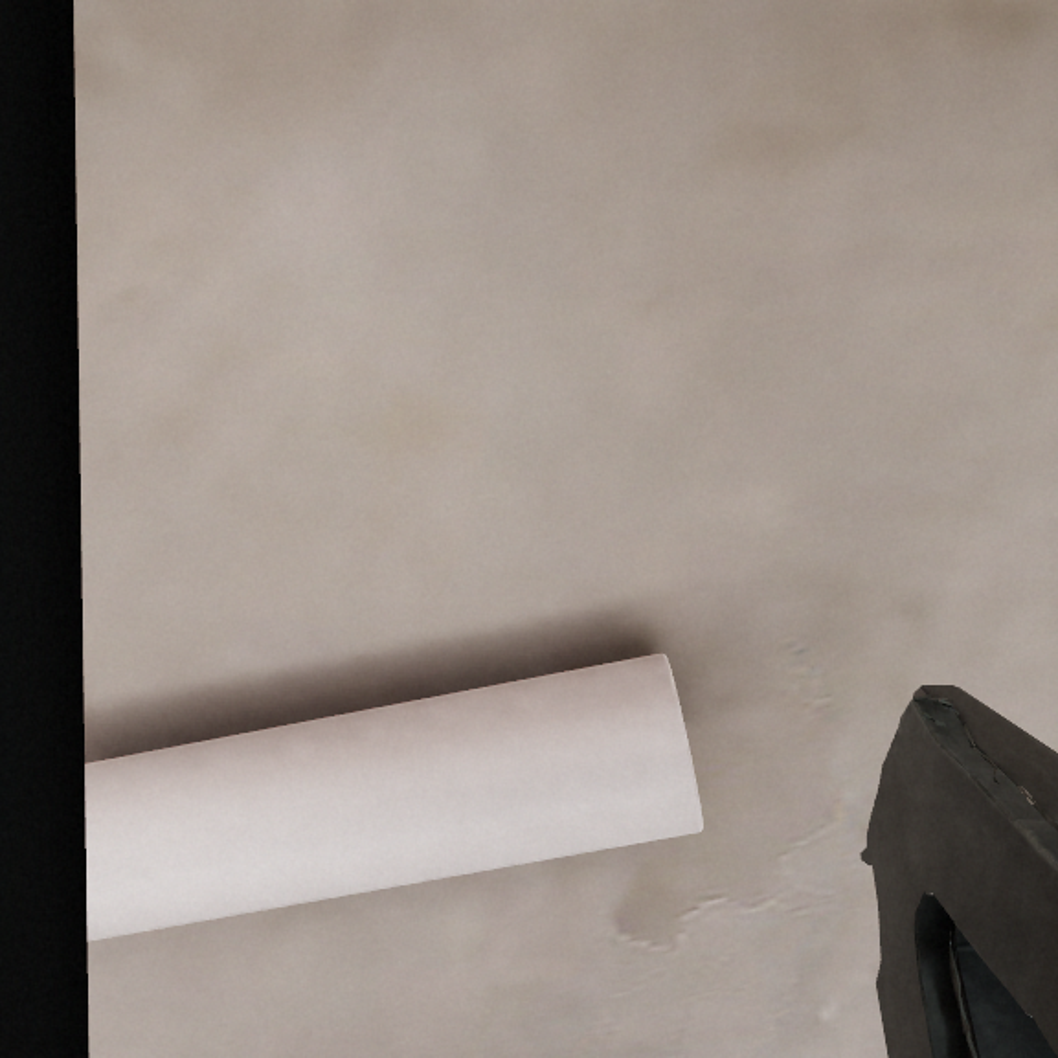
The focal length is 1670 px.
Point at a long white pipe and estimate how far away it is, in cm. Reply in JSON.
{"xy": [326, 814], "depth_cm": 28.1}
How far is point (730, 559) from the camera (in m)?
0.286
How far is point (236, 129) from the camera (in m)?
0.237
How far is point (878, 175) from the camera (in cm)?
24.4
